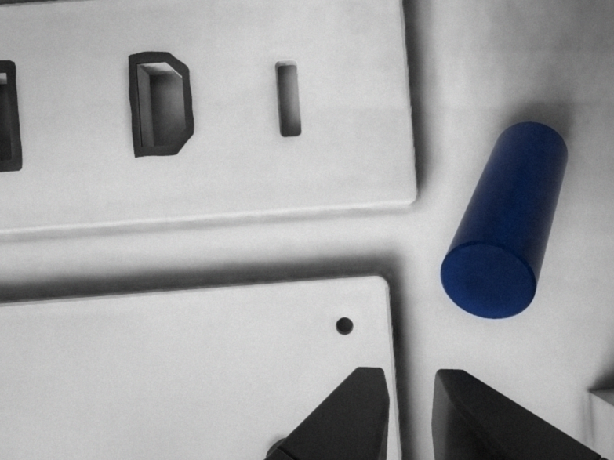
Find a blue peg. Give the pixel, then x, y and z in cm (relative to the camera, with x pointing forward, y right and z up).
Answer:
(520, 215), at (12.2, 3.7, 0.2)

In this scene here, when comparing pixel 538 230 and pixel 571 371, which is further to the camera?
pixel 571 371

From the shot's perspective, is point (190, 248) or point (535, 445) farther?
point (190, 248)

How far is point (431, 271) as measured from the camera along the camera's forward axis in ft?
0.532

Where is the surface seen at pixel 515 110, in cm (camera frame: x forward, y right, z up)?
(16.2, 4.8, 2.7)

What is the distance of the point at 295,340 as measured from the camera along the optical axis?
155 mm

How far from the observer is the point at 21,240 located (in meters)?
0.167

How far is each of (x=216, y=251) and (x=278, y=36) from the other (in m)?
0.050

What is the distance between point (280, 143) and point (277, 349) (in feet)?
0.146

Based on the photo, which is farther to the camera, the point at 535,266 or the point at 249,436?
the point at 249,436

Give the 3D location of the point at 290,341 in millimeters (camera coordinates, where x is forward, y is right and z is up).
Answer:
(155, -4, -24)

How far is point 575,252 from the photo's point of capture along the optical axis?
161mm

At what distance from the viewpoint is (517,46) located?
162 mm

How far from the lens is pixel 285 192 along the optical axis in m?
0.156

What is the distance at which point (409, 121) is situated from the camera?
0.155 metres

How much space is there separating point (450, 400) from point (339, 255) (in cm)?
7.4

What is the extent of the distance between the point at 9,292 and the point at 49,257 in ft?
0.040

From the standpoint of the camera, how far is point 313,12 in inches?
6.17
